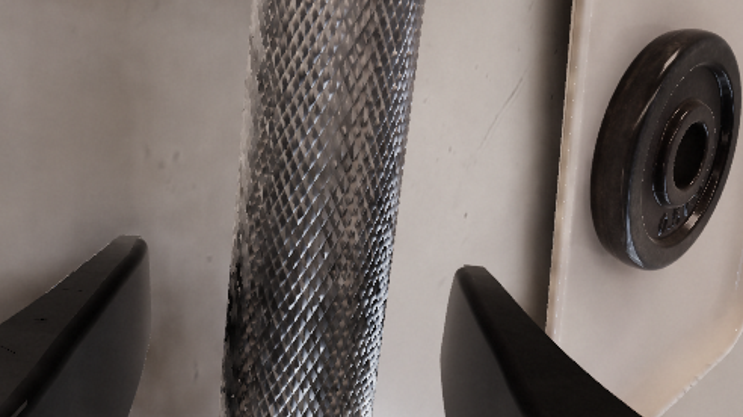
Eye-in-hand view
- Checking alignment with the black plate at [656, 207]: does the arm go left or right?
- right
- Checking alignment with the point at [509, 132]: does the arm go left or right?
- right
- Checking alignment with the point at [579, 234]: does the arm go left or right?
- right
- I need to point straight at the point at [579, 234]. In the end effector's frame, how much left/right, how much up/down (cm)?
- right: 9.4 cm; down: 5.6 cm
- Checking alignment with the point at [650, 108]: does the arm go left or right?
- right
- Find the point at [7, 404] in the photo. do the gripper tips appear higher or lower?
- higher
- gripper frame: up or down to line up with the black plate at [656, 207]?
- down
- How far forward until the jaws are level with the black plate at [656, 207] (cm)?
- 13.0 cm
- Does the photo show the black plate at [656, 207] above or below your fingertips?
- above
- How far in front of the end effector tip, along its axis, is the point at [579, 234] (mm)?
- 116 mm
